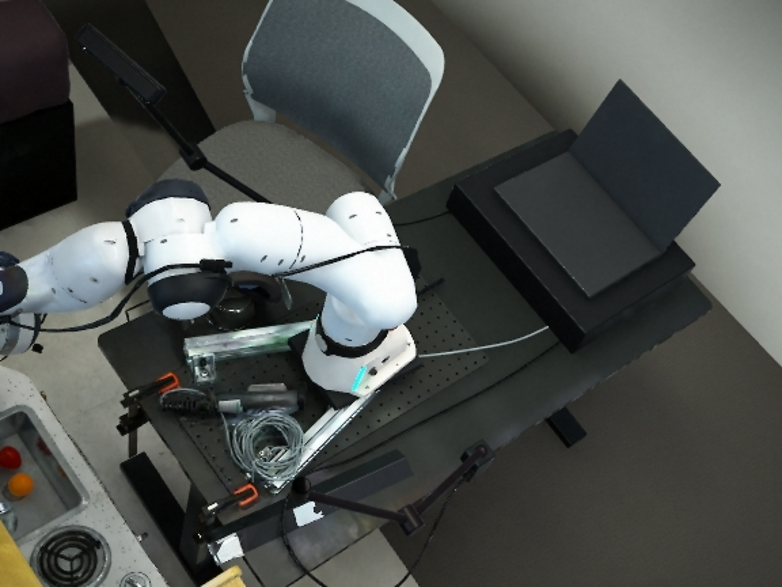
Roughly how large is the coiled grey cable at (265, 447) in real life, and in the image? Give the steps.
Physical size ≈ 12.4 cm
Opposite edges: (234, 451), (303, 444)
Size in the image = √((303 - 234)² + (451 - 444)²) = 69 px
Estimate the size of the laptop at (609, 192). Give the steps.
Physical size ≈ 37.6 cm
Opposite edges: (544, 250), (675, 135)
Size in the image = √((675 - 544)² + (250 - 135)²) = 174 px
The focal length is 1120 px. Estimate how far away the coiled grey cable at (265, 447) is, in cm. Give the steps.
Distance = focal length · physical size / size in the image = 1120 · 12.4 / 69 = 201.3 cm
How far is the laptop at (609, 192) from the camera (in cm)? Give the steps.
Distance = focal length · physical size / size in the image = 1120 · 37.6 / 174 = 242.0 cm
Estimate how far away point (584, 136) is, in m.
2.556
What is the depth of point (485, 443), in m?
2.181
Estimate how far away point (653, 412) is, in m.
3.235
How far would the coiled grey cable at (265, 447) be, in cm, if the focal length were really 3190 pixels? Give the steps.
Distance = focal length · physical size / size in the image = 3190 · 12.4 / 69 = 573.3 cm
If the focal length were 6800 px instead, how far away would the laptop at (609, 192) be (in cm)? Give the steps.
Distance = focal length · physical size / size in the image = 6800 · 37.6 / 174 = 1469.4 cm
